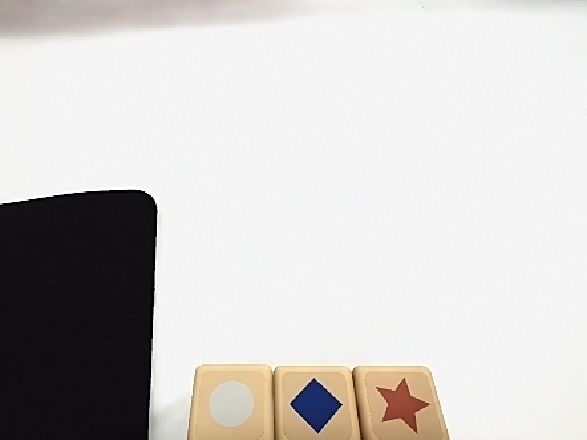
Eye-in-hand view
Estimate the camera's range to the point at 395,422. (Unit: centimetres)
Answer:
6.5 cm
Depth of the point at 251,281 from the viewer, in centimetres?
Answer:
15.4 cm
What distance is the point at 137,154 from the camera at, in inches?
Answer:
8.5 in
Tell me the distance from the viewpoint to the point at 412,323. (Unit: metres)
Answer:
0.145 m
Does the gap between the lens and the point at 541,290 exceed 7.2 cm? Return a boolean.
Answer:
true
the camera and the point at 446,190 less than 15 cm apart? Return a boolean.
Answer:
false
